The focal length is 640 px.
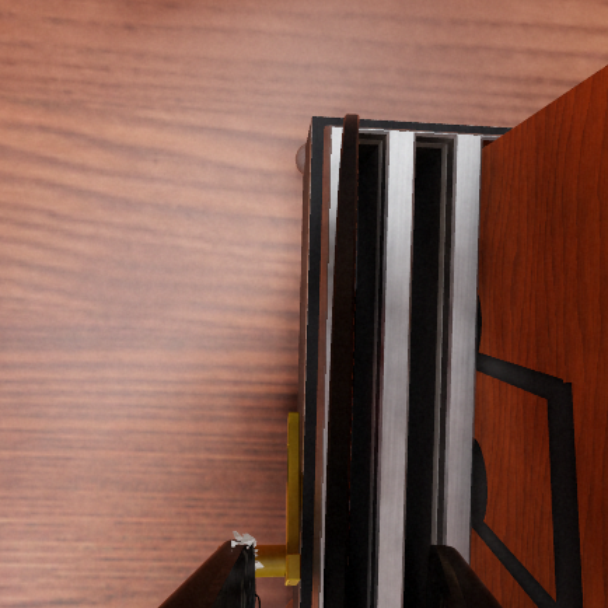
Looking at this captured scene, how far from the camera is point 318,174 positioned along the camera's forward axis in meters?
0.171

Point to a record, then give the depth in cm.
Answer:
(339, 416), 8.1 cm

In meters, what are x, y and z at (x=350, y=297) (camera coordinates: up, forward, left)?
(0.001, 0.086, -0.006)

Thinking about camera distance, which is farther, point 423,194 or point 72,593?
point 72,593

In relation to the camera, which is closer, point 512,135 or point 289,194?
point 512,135

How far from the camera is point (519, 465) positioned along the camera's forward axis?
137 millimetres

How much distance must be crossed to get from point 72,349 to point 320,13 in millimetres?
142

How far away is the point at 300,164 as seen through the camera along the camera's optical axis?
21.1 cm

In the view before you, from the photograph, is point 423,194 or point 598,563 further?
point 423,194

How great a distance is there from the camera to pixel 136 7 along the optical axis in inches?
8.55

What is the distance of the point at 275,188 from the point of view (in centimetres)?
22.1

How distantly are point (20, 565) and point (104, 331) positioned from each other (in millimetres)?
82

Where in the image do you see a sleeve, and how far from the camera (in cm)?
[569, 547], 11.2 cm

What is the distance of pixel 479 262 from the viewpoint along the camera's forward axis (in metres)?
0.166

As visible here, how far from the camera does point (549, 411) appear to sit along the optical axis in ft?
0.399

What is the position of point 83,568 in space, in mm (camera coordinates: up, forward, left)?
(-88, 221, 73)

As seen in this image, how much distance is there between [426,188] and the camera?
0.639 ft

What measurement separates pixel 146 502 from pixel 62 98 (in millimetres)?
137

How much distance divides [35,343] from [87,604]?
0.089m
